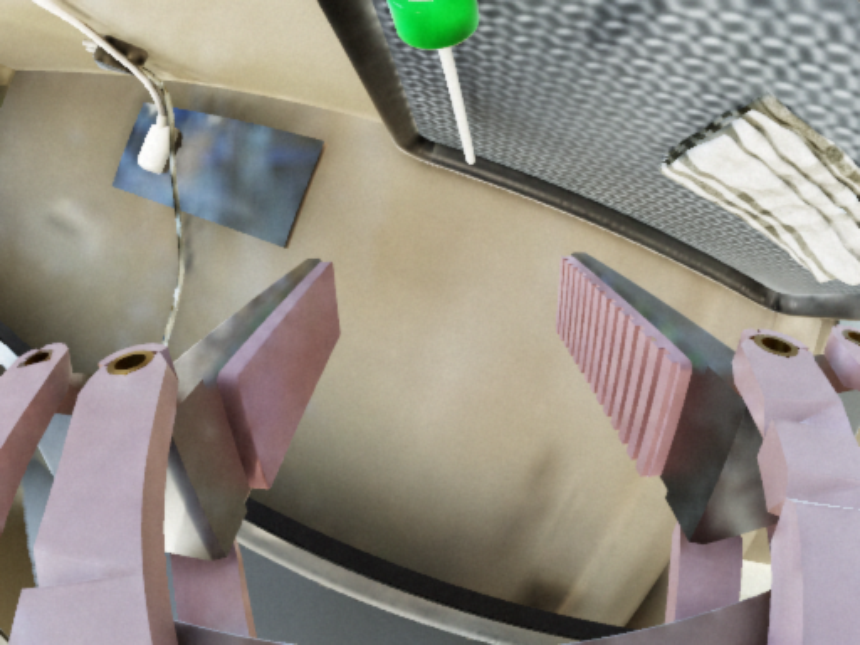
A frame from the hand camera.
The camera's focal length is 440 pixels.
Counting only the direction the gripper points, the socket plate at 239,180 is ahead of the jaw tips by 10.0 inches.
The left/right gap between the gripper fingers and the striped cloth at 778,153 measures 5.0 inches to the right.
The distance from the camera to the white power cord at 57,12 is 6.7 inches.
Measured from the camera, the striped cloth is 4.7 inches away.
In the gripper frame, the vertical correction needed to align with the white power cord at 57,12 is 6.8 inches up.
The arm's lateral step to align the jaws with the white power cord at 57,12 is 10.6 inches to the left.
The z-distance from the camera to pixel 630,266 is 12.6 inches.
In the wrist camera image, the vertical offset of the socket plate at 239,180 from the gripper's pointing line is 0.7 inches up.
